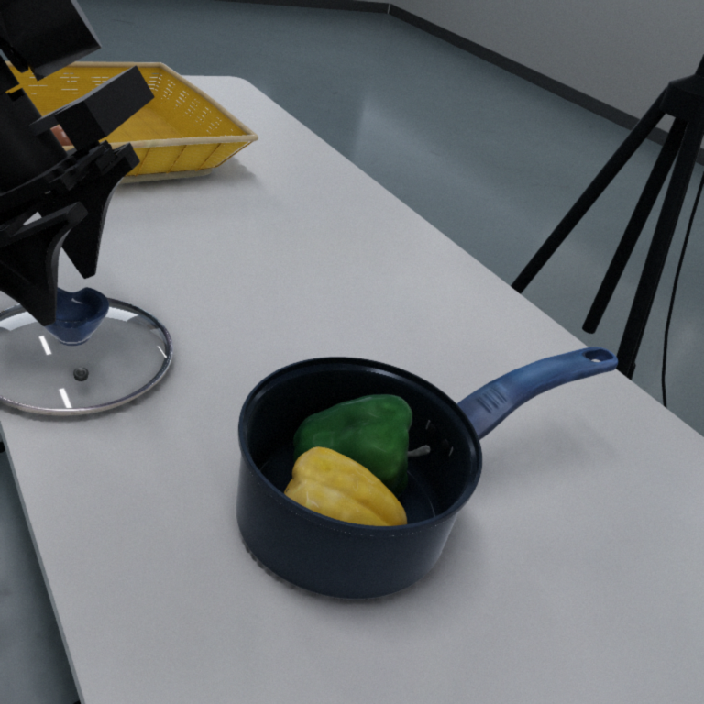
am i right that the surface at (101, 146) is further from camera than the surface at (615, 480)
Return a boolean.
False
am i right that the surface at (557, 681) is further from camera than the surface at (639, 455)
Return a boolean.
False
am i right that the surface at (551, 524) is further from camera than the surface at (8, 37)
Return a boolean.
True
